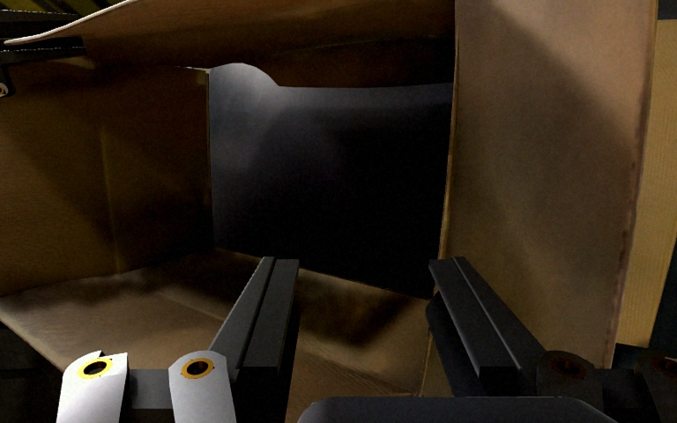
> Find how much the spot at pixel [625, 88] is above or below the end effector axis, per the wrist camera. (in inches) Reply in plain English.
Looks like 2.6 inches up.
> How far the fingers are from the spot at pixel [577, 66] in inches? Reply in plain English.
Roughly 4.6 inches.
> How far should I advance the hand so its fingertips are level with the spot at pixel [210, 280] in inches? Reply in plain English.
Roughly 14.1 inches ahead of the tips.
> Is the tool tip left of the spot at pixel [210, 280]? Reply YES or NO.
NO
